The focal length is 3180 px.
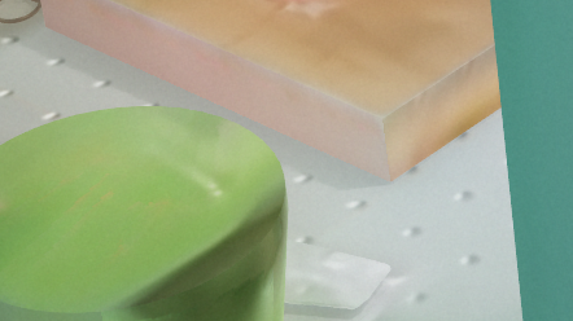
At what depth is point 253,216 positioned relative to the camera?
3.044ft

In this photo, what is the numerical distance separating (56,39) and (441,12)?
0.505 feet

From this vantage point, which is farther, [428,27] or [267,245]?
[428,27]

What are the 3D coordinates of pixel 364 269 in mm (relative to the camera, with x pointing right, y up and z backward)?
(25, -35, -1017)

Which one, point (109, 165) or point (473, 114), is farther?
point (473, 114)

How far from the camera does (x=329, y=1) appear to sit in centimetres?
111.3

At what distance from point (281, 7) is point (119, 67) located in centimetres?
6.9

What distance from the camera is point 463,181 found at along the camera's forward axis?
3.475 feet

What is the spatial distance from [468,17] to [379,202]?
80 mm

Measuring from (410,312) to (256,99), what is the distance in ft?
0.410

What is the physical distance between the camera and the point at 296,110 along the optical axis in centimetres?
108.1

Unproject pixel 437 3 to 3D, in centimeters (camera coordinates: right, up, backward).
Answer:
(5.2, 5.5, -110.3)

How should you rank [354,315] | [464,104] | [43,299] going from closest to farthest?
[43,299] < [354,315] < [464,104]

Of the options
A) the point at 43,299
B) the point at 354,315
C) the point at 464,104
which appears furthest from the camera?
the point at 464,104

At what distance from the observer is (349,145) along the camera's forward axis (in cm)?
106.9

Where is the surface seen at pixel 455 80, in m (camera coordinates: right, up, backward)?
(0.057, 0.027, -1.068)

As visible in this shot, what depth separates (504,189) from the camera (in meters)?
1.053

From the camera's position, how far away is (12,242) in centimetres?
93.2

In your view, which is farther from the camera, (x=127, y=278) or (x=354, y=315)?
(x=354, y=315)

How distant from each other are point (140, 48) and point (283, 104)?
7.2 centimetres

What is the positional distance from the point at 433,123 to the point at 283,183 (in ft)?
0.454

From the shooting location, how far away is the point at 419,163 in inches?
42.17

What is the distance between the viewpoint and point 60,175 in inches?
37.72
